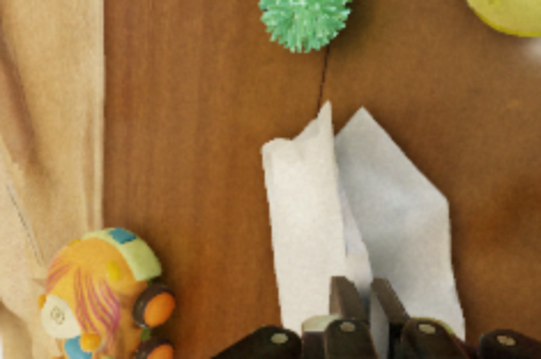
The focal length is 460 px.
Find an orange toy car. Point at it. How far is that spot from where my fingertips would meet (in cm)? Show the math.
Where the fingertips would meet: at (356, 301), depth ≈ 16.7 cm
Orange toy car: at (100, 348), depth ≈ 31.6 cm
Ahead = object depth - fingertip depth = 31.6 - 16.7 = 14.9 cm
Right of the fingertips ≈ -15.3 cm
Down from the fingertips ≈ 6.3 cm
Straight-line distance = √(ahead² + right² + down²) = √(14.9² + (-15.3)² + 6.3²) = 22.3 cm
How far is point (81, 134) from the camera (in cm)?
35.1
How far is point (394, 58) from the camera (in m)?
0.194
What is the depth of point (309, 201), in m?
0.216
